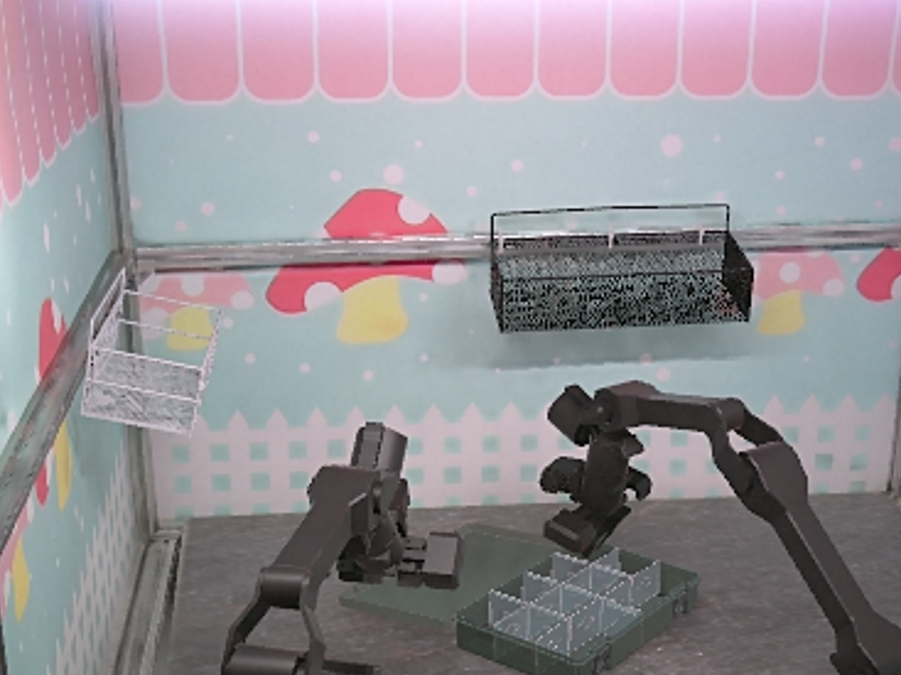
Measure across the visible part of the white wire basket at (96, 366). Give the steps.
Actual size ~ 15.5 cm
Edges: (88, 339), (213, 362)
Apparent size = sqrt((213 - 88)**2 + (362 - 339)**2) = 127 px
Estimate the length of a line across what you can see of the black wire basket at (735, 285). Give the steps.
Actual size ~ 37.9 cm
Edges: (491, 272), (748, 261)
Apparent size = sqrt((748 - 491)**2 + (272 - 261)**2) = 257 px
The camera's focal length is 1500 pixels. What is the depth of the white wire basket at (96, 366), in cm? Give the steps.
Distance = focal length * actual size / apparent size = 1500 * 15.5 / 127 = 183.1 cm
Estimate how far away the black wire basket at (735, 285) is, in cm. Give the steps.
Distance = focal length * actual size / apparent size = 1500 * 37.9 / 257 = 221.2 cm
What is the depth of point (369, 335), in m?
2.28
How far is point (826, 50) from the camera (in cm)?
219.0
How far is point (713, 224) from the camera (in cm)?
225.5
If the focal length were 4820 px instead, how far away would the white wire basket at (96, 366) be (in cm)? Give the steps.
Distance = focal length * actual size / apparent size = 4820 * 15.5 / 127 = 588.3 cm
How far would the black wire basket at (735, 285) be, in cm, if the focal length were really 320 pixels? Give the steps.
Distance = focal length * actual size / apparent size = 320 * 37.9 / 257 = 47.2 cm
